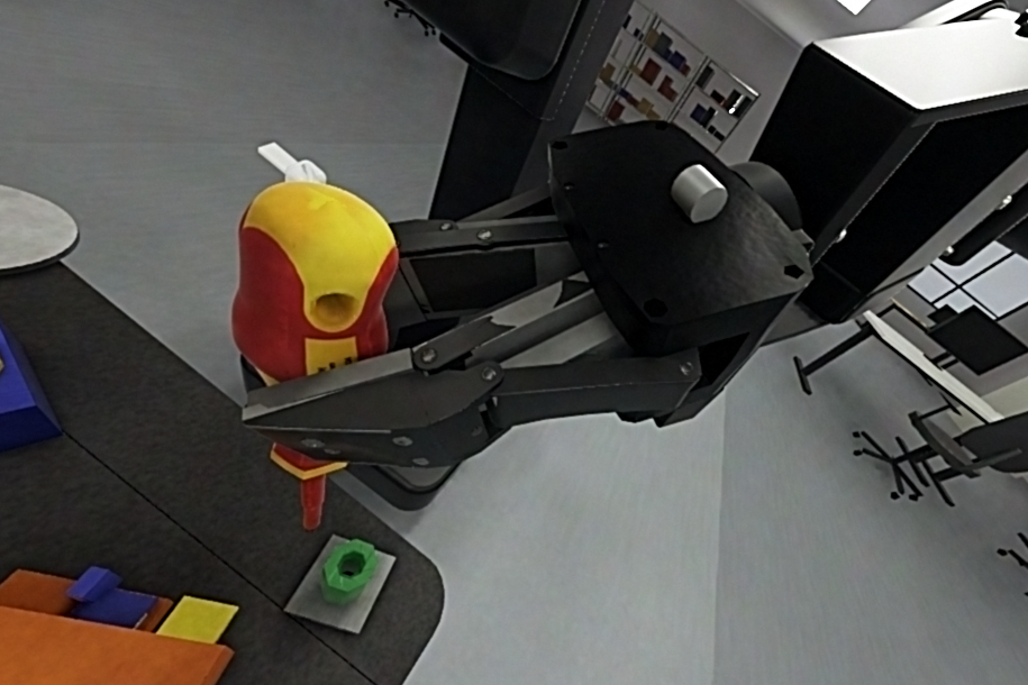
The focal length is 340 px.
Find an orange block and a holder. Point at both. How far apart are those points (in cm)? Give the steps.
Orange block: pixel (74, 651), depth ≈ 17.3 cm
Holder: pixel (328, 592), depth ≈ 23.3 cm
Gap in the image plane ≈ 8.9 cm
Depth gap = 23.3 − 17.3 = 6.0 cm
Straight-line distance = √(gap in the image plane² + depth gap²) = √(8.9² + 6.0²) = 10.7 cm
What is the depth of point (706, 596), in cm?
126.4
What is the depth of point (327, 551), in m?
0.27
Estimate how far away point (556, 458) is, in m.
1.32
